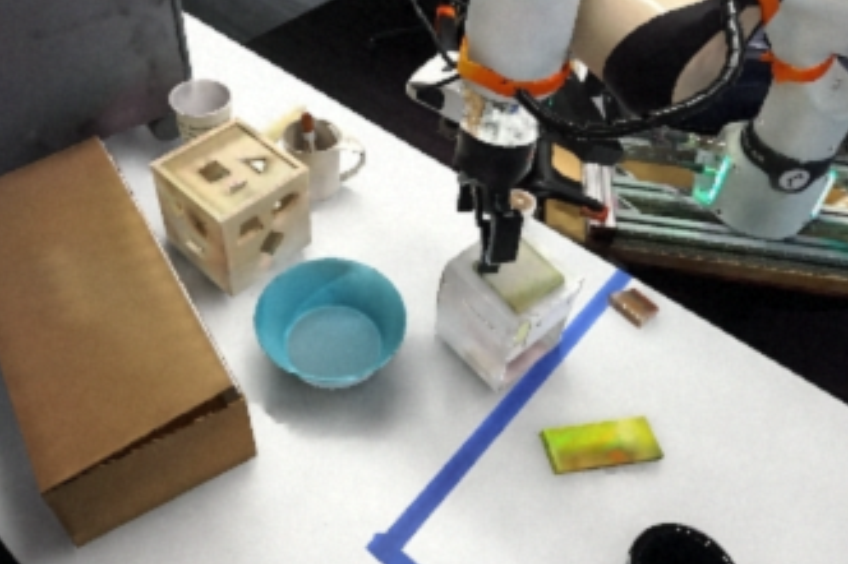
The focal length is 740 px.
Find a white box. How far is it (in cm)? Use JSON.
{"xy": [466, 320], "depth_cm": 87.5}
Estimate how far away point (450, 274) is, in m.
0.863
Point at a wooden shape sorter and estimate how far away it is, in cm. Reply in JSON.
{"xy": [238, 151], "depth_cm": 97.1}
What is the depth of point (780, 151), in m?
1.007
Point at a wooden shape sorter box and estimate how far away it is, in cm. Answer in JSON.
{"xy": [213, 248], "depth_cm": 93.3}
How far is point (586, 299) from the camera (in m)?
1.007
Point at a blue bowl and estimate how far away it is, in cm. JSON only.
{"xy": [343, 312], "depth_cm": 96.6}
